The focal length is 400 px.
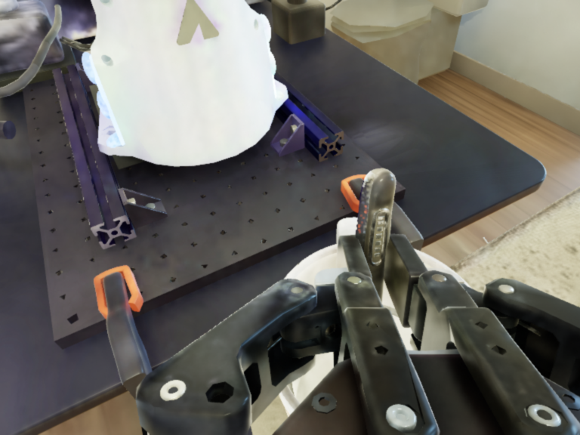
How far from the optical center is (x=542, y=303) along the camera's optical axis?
0.11 m

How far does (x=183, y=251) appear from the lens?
324mm

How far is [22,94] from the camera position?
54.1cm

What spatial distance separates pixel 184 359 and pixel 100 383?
21.6cm

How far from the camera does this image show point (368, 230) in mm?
156

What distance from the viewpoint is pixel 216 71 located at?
0.30m

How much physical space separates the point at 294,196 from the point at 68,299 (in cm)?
19.7

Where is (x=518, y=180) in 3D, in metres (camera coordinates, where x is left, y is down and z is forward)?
(-0.221, -0.036, 0.382)

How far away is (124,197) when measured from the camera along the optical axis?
0.33 metres

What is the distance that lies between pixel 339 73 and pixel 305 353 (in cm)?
48.9

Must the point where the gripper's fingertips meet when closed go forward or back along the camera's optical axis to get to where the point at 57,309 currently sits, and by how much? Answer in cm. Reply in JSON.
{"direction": "forward", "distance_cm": 12.0}

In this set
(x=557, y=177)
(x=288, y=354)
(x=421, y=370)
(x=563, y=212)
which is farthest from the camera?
(x=557, y=177)

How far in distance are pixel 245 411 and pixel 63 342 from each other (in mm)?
254

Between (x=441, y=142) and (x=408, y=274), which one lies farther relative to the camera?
(x=441, y=142)

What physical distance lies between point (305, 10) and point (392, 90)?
0.648ft

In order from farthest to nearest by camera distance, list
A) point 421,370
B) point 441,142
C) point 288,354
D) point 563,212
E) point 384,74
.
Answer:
1. point 384,74
2. point 441,142
3. point 563,212
4. point 288,354
5. point 421,370

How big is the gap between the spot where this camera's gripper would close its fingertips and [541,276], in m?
0.21

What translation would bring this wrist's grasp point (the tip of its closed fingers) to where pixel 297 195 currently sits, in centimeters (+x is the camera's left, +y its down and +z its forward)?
(2.7, -3.7, 19.2)

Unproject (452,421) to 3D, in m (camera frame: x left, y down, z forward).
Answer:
(-0.032, 0.040, 0.078)

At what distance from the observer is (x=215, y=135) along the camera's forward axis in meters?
0.33

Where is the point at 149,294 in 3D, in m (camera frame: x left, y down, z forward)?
(0.104, 0.057, 0.297)

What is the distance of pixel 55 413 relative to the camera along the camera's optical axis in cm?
25.4

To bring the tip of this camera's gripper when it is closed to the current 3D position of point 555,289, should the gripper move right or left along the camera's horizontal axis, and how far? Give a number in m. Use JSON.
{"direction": "right", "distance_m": 0.162}

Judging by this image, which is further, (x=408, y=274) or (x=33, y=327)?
(x=33, y=327)

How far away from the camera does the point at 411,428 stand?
0.07 meters

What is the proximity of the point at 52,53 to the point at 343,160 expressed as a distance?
16.78 inches

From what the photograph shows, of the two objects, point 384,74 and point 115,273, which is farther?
point 384,74
